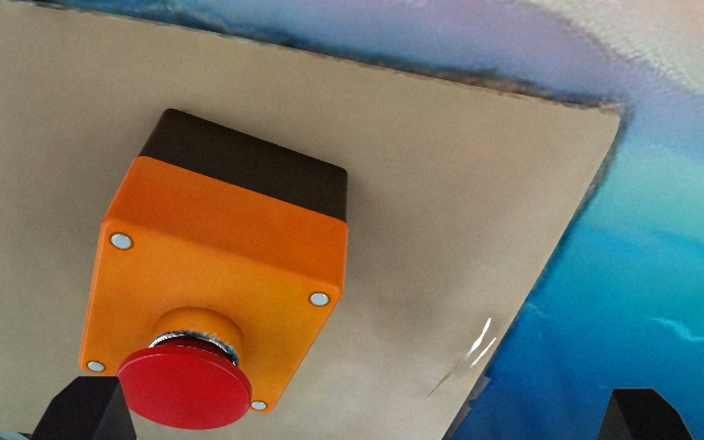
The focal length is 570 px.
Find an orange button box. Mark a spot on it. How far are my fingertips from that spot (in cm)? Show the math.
Where the fingertips would meet: pixel (359, 410), depth ≈ 10.1 cm
Orange button box: pixel (261, 278), depth ≈ 16.7 cm
Ahead = object depth - fingertip depth = 16.7 - 10.1 = 6.6 cm
Right of the fingertips ≈ -2.8 cm
Down from the fingertips ≈ -1.6 cm
Straight-line distance = √(ahead² + right² + down²) = √(6.6² + (-2.8)² + (-1.6)²) = 7.3 cm
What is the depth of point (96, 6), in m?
0.188
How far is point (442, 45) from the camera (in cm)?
19.0
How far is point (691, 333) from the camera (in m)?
0.279
